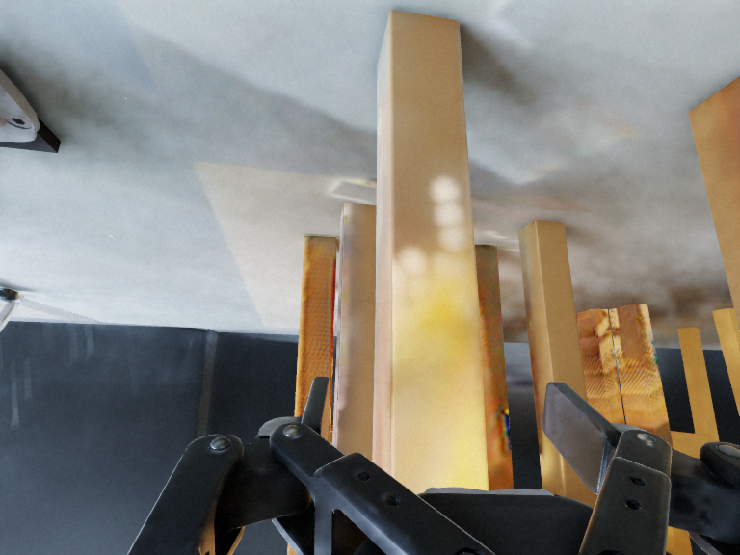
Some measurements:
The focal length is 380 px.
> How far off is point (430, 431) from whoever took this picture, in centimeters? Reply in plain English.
It's roughly 16.2 centimetres from the lens.
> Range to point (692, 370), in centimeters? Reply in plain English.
It's about 135.9 centimetres away.
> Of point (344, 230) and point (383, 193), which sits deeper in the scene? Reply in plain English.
Point (344, 230) is the more distant one.
